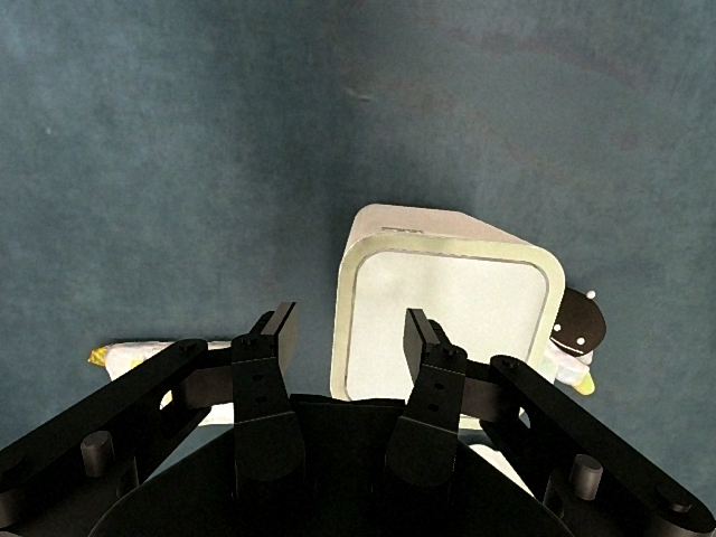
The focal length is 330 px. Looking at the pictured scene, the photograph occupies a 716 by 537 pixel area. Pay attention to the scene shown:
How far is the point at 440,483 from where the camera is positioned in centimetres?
5.4

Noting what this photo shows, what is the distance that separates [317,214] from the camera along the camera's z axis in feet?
1.150

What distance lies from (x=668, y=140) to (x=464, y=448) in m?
0.410

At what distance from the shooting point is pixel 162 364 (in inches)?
3.75

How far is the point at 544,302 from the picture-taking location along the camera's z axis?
0.205 meters

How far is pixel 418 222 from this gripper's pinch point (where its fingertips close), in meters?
0.118

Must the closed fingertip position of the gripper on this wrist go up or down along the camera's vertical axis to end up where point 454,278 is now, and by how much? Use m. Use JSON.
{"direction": "up", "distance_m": 0.022}

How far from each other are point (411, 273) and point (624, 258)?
12.16 inches

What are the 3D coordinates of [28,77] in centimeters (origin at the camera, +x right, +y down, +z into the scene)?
(-31.3, -18.1, 31.2)

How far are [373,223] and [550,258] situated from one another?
0.112 meters

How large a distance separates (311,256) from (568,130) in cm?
28.8

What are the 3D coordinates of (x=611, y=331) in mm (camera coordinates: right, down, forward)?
(302, 75, 391)

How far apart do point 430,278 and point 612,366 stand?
0.360 m

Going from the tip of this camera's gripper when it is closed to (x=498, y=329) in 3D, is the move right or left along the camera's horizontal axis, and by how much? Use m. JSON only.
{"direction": "right", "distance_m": 0.093}

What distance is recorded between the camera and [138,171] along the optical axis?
339 mm

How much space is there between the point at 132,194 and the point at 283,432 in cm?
37.7

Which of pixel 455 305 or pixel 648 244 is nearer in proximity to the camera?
pixel 455 305

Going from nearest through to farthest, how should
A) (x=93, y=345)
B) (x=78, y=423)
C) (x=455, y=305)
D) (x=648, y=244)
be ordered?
(x=78, y=423) → (x=455, y=305) → (x=648, y=244) → (x=93, y=345)

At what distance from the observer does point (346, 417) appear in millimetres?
80

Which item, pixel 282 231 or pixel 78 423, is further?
pixel 282 231

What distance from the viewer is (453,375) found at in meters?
0.090

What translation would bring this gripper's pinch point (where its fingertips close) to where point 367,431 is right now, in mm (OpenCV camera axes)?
(5, 10, -79)

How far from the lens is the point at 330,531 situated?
2.12 inches

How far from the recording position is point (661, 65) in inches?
11.89

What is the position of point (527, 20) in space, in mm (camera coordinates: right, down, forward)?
(151, -220, 292)

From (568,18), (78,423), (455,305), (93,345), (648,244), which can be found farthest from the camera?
(93,345)
